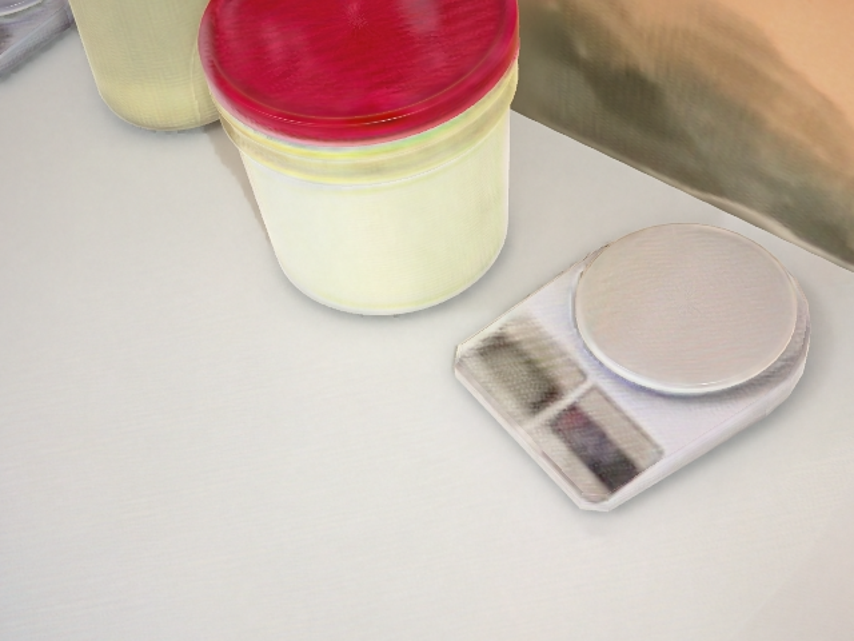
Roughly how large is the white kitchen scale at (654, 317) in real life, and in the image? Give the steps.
Physical size ≈ 21.2 cm
Opposite edges: (519, 444), (781, 264)
Apparent size = √((781 − 519)² + (444 − 264)²) = 318 px
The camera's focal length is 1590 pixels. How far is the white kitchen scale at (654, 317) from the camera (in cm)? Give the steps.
Depth = focal length × physical size / apparent size = 1590 × 21.2 / 318 = 106.0 cm
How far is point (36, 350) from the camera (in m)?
1.10
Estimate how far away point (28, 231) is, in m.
1.18
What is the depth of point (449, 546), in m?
0.96
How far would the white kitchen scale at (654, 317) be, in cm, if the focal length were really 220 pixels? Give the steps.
Depth = focal length × physical size / apparent size = 220 × 21.2 / 318 = 14.7 cm
